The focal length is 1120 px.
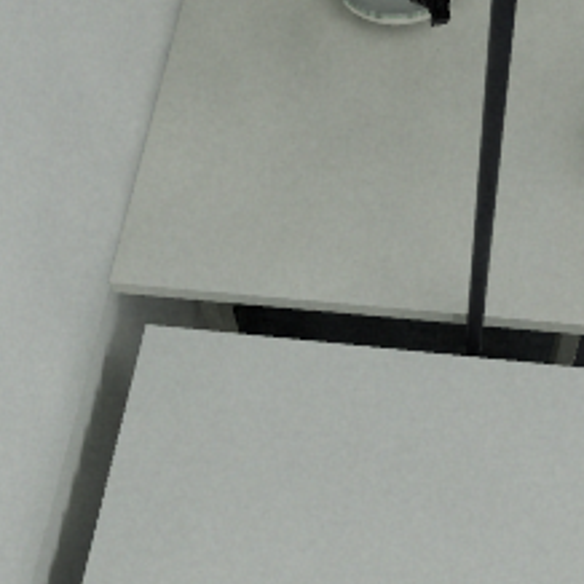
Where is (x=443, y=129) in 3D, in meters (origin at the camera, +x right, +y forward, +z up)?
(0.189, 1.386, 0.202)

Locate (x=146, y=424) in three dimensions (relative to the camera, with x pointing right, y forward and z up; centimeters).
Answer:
(-16.1, 123.2, -14.6)

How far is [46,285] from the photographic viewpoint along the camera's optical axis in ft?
3.741

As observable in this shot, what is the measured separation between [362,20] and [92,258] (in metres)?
0.507

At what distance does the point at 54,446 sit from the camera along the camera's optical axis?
1.207 meters

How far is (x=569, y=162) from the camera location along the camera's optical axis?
134.6 centimetres

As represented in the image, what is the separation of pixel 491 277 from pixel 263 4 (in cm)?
51.9

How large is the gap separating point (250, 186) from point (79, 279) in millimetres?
261

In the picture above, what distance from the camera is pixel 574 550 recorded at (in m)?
1.121

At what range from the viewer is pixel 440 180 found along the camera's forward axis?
1.351 metres

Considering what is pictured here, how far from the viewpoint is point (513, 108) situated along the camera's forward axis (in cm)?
139.2

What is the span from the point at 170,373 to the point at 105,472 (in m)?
0.210

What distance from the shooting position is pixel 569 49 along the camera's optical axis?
1.427m

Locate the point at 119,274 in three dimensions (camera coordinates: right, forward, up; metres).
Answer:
(-0.207, 1.332, 0.021)

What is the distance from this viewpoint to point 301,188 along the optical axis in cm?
136.5

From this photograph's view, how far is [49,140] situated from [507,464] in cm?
57.5

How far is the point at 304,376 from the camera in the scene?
4.069ft

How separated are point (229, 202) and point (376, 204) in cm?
18.1
